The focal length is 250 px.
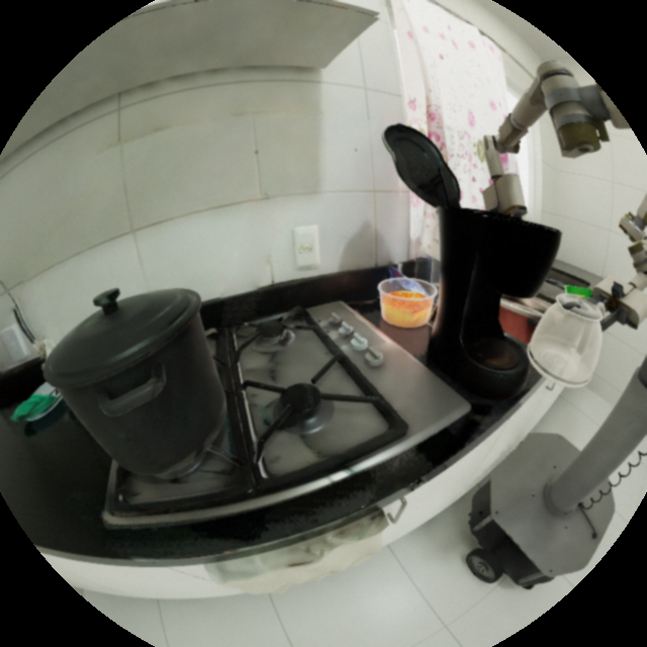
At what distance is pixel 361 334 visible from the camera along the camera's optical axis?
1.958 feet

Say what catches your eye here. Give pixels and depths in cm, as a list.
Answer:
- black coffee maker (474, 349): 42.6 cm
- large pot (152, 436): 20.9 cm
- coffee carafe (568, 364): 25.9 cm

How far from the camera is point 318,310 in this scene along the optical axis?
729 mm

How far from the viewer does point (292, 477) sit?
0.274 metres

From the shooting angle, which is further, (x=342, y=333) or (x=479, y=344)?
(x=342, y=333)

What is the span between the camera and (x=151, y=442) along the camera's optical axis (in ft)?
0.689

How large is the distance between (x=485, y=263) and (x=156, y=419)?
1.590 feet

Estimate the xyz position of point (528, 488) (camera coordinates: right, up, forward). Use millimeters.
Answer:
(772, -623, 573)

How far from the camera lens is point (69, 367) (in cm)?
15.4

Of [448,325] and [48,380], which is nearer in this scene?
[48,380]

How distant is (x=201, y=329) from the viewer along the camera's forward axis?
0.958ft

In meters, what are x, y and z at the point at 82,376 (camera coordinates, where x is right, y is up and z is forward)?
(-0.222, -0.049, 0.152)

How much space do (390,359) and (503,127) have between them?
62.5 cm

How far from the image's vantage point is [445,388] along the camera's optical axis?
1.329ft

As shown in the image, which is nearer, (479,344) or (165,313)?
(165,313)

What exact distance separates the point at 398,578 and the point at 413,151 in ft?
4.812

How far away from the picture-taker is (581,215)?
1035mm

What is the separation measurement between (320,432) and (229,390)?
0.616 ft
